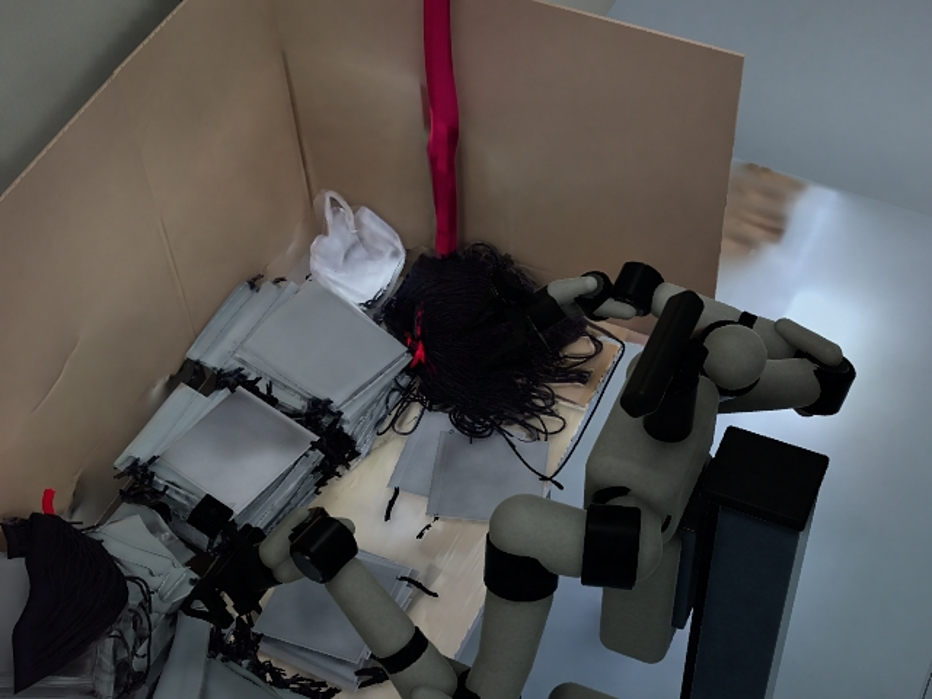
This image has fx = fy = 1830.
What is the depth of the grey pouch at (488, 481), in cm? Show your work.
Actual span ~ 16.9 cm
Endpoints: (432, 474), (544, 488)
Apparent span = sqrt((544 - 432)**2 + (488 - 474)**2) = 113 px
Depth = focal length * actual span / apparent span = 1830 * 16.9 / 113 = 273.7 cm
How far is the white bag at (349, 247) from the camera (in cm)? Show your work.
Actual span ~ 14.5 cm
Endpoints: (323, 228), (395, 282)
Apparent span = sqrt((395 - 323)**2 + (282 - 228)**2) = 90 px
Depth = focal length * actual span / apparent span = 1830 * 14.5 / 90 = 294.8 cm
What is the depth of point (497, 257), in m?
2.894
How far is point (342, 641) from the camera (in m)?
2.534
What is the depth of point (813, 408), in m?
2.487
